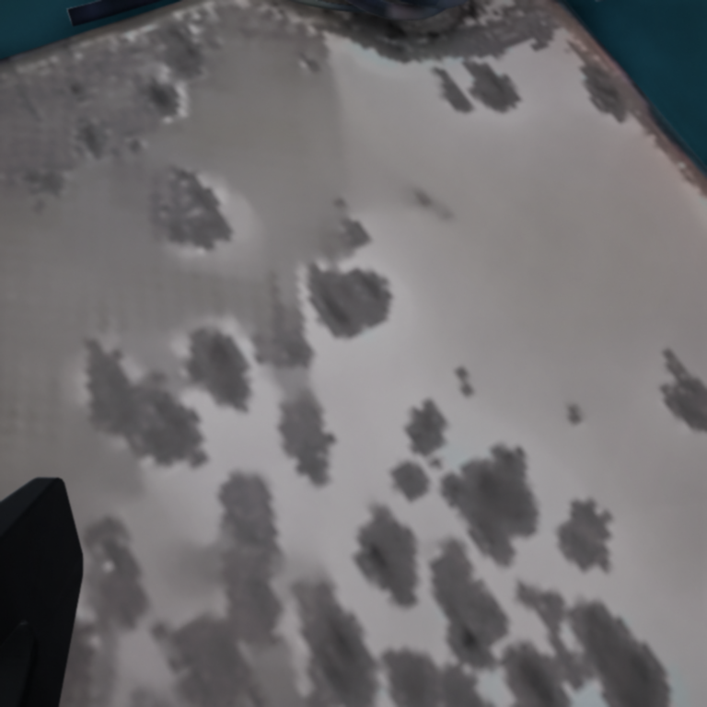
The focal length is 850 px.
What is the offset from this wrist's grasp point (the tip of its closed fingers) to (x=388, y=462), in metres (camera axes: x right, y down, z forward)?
(0.002, 0.005, 0.081)

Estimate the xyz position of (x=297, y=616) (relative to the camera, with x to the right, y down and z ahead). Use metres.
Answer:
(-0.010, 0.049, 0.159)

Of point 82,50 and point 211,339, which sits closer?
point 211,339

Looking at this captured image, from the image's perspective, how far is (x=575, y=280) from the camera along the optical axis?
0.662ft

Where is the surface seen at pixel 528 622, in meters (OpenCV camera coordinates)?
(0.034, 0.053, 0.167)

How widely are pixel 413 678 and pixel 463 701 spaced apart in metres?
0.010

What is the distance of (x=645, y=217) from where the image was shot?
0.213 metres

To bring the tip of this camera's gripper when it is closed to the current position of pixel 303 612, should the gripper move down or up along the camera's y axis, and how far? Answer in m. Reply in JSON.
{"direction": "down", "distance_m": 0.031}

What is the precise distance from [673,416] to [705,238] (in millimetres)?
51

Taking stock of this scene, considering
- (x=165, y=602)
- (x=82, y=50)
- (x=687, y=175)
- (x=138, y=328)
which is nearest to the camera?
(x=165, y=602)

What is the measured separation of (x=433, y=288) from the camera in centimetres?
19.3

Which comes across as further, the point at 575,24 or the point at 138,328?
the point at 575,24

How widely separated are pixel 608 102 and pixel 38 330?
0.155 meters

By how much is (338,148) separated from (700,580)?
0.410ft

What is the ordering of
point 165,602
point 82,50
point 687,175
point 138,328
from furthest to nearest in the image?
point 687,175, point 82,50, point 138,328, point 165,602

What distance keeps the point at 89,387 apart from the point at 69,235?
35 mm

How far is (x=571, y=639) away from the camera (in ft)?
0.548

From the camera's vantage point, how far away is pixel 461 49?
224 mm

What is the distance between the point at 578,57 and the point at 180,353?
137 millimetres

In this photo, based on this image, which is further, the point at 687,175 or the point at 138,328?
the point at 687,175

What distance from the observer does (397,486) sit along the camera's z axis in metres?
0.173

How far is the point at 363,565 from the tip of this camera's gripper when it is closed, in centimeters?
7.6

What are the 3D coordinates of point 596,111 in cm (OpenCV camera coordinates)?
(6.4, -6.4, 22.5)

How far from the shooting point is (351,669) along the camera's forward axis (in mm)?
157

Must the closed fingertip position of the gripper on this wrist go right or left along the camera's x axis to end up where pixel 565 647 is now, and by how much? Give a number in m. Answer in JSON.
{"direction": "right", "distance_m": 0.036}

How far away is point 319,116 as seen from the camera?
0.207 metres

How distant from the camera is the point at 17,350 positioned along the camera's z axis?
0.170 meters
